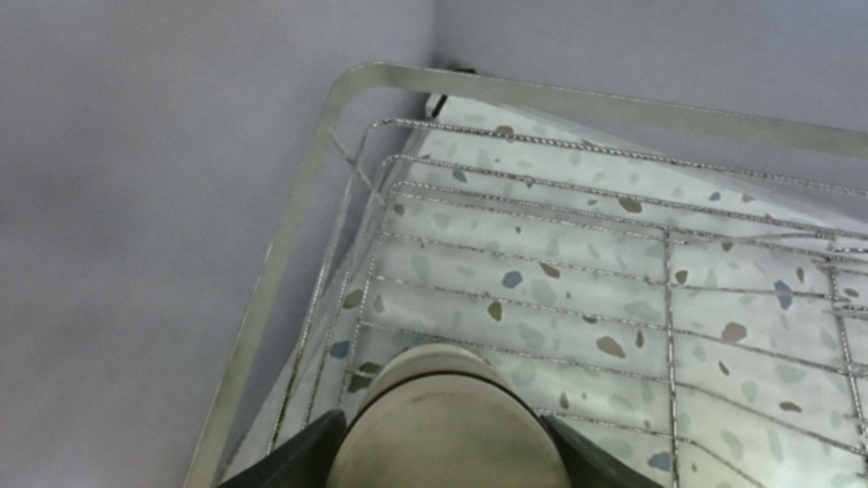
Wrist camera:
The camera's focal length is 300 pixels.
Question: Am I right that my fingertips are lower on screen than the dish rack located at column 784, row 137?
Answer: Yes.

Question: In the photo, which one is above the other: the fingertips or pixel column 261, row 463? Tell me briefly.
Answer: In the photo, the fingertips are above pixel column 261, row 463.

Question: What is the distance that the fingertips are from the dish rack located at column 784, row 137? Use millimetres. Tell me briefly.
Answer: That's about 191 millimeters.

